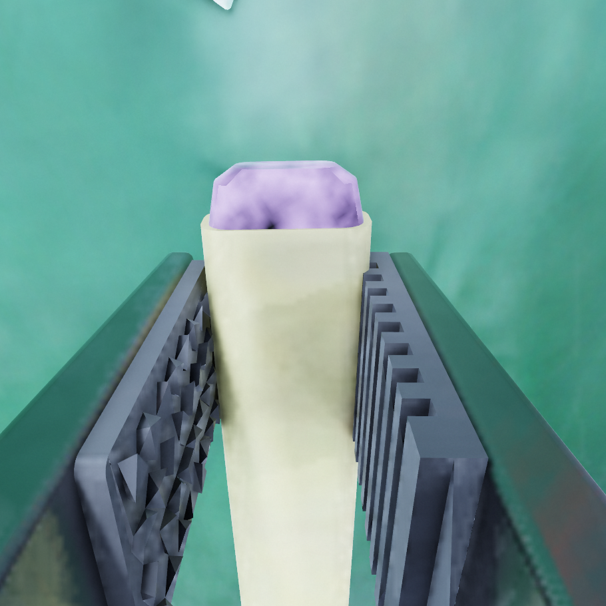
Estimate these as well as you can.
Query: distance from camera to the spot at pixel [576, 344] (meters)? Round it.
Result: 0.15 m
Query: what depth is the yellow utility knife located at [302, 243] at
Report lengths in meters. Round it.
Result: 0.05 m
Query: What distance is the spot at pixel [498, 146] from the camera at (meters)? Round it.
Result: 0.13 m
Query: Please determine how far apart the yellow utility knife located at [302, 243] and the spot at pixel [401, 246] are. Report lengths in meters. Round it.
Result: 0.09 m
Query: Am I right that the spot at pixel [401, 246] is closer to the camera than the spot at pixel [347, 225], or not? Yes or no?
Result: No
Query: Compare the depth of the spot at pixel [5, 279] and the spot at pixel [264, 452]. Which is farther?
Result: The spot at pixel [5, 279]
